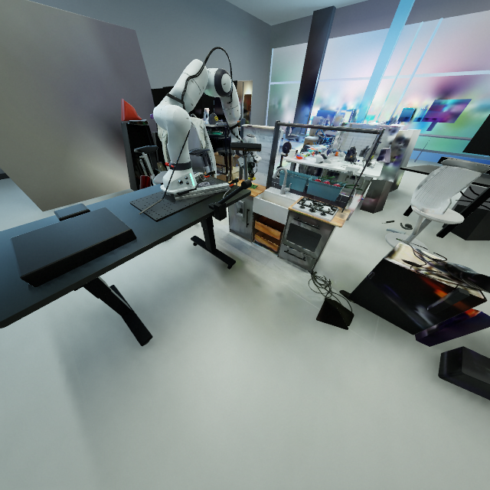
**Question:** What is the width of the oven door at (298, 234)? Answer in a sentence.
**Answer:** The oven door at (298, 234) is approximately 1.1 feet in width.

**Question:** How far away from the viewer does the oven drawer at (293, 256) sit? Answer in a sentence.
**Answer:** The distance from the camera to the oven drawer at (293, 256) is 4.8 feet.

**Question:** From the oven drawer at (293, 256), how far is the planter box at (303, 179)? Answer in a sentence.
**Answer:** The vector from the oven drawer at (293, 256) to the planter box at (303, 179) has a length of 2.2 feet.

